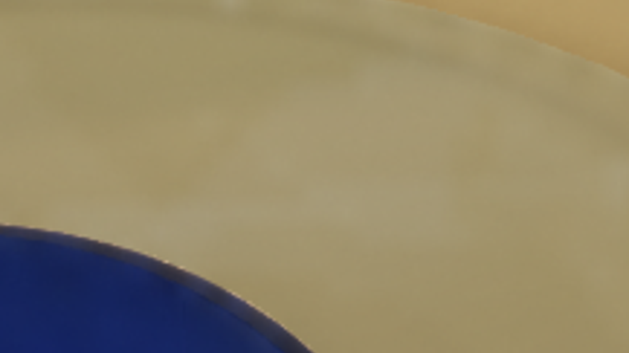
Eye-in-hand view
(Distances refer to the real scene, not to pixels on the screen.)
Length of the straight line joining the point at (355, 351) and the point at (53, 99)? Approximately 94mm
The point at (230, 131) from the point at (213, 13), distance? Approximately 48mm
Which of the point at (355, 351) and the point at (213, 13) is the camera farther from? The point at (213, 13)
Judging by depth only, is the point at (230, 131) nearer to the viewer than the point at (592, 15)? Yes
